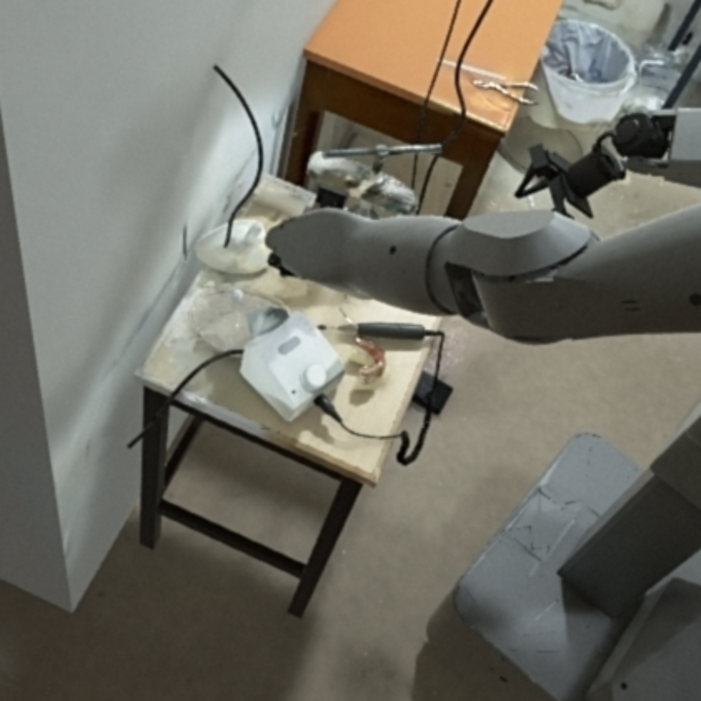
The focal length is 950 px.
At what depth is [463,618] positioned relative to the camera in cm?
166.5

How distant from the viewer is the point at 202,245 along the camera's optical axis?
1494 mm

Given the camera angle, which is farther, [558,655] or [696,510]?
[558,655]

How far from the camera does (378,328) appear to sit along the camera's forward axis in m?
1.457

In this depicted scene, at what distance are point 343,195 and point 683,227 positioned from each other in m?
0.651

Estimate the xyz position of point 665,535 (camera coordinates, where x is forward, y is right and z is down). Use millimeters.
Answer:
(1480, 482, 282)

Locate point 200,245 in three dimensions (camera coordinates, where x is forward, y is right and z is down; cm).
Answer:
(149.6, -23.9, -16.7)

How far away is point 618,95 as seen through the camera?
7.909ft

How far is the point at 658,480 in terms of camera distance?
1.415 m

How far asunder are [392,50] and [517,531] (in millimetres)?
910

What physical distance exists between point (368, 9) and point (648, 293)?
3.802ft

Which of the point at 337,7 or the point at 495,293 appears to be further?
the point at 337,7

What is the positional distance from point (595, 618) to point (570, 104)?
4.337 ft

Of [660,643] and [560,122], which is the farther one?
[560,122]

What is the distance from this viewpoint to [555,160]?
4.614ft

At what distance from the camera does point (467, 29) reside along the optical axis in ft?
5.753

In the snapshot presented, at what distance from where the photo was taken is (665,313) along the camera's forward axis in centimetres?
76.0
